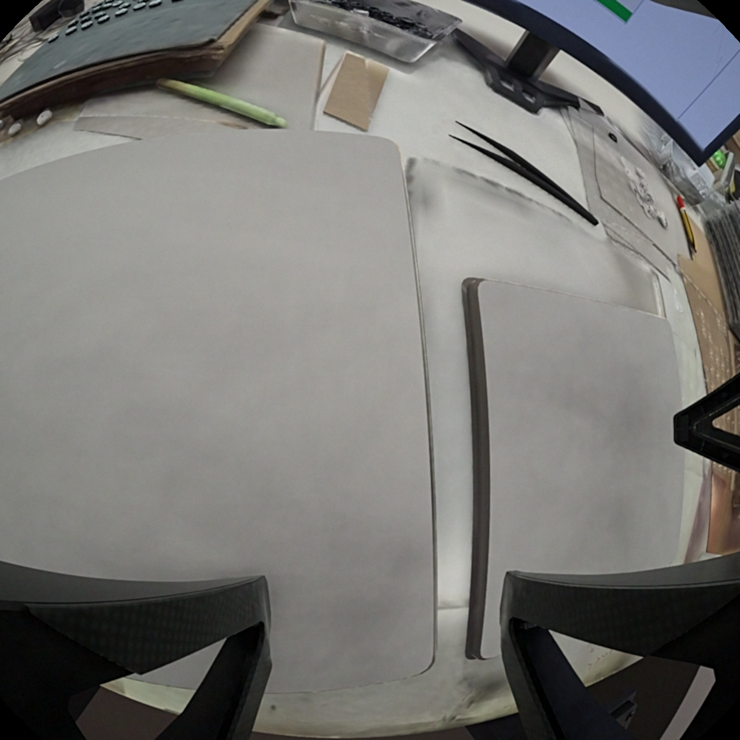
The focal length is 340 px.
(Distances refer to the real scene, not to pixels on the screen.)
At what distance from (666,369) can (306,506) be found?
0.918ft

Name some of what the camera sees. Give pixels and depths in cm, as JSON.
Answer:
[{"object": "black tweezers", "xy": [566, 198], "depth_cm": 21.0}, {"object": "small brown card", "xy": [364, 84], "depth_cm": 19.3}]

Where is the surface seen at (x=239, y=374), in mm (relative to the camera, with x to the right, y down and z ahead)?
(-37, 1, 93)

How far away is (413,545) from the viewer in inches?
3.72

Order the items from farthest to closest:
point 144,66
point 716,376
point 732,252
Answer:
1. point 732,252
2. point 716,376
3. point 144,66

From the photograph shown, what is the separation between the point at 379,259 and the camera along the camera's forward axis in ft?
0.357

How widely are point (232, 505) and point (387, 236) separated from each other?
0.325ft

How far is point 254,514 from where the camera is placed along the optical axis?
0.284ft

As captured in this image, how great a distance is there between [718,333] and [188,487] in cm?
51.5

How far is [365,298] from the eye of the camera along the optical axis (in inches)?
4.14

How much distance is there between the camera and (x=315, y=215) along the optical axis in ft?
0.351

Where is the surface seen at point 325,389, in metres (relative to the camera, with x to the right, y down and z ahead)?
(-0.013, 0.006, 0.097)

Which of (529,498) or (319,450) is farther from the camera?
(529,498)

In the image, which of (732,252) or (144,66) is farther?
(732,252)

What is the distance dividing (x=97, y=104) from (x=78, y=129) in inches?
1.20

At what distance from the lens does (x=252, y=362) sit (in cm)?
9.4

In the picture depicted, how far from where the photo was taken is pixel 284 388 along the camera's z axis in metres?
0.095

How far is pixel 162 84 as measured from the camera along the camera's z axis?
0.498ft
